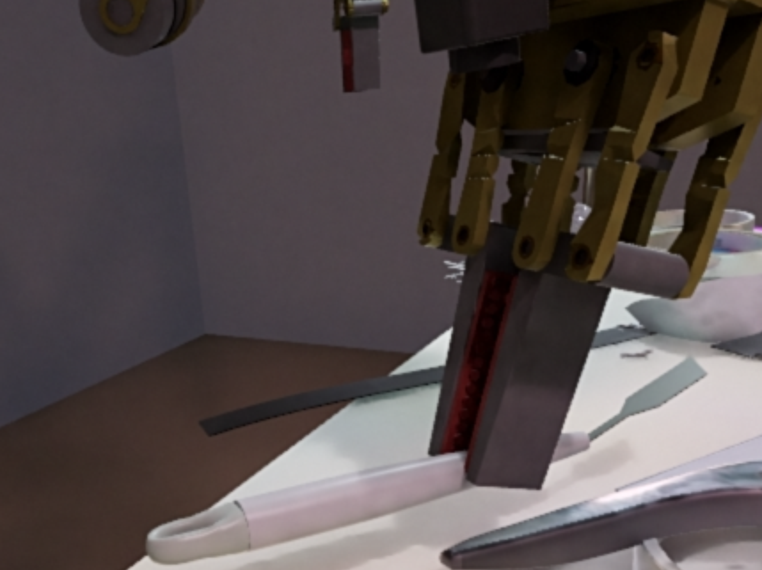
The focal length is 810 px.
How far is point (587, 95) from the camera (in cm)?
19.0
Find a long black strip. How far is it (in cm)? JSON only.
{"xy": [317, 396], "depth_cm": 37.0}
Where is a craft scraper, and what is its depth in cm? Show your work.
Location: (302, 506)
Edges: (146, 549), (464, 472)
Size in pixels = sqrt((464 - 146)**2 + (549 - 472)**2) = 327 px
Real size ~ 9.0 cm
Distance from the camera = focal length * real size / size in pixels = 810 * 9.0 / 327 = 22.3 cm
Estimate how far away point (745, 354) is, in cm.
37.3
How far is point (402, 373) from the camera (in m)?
0.390
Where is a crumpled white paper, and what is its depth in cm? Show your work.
Location: (738, 309)
Edges: (735, 277), (747, 335)
Size in pixels = sqrt((747 - 735)**2 + (335 - 277)**2) = 59 px
Real size ~ 2.8 cm
Distance from the camera = focal length * real size / size in pixels = 810 * 2.8 / 59 = 38.4 cm
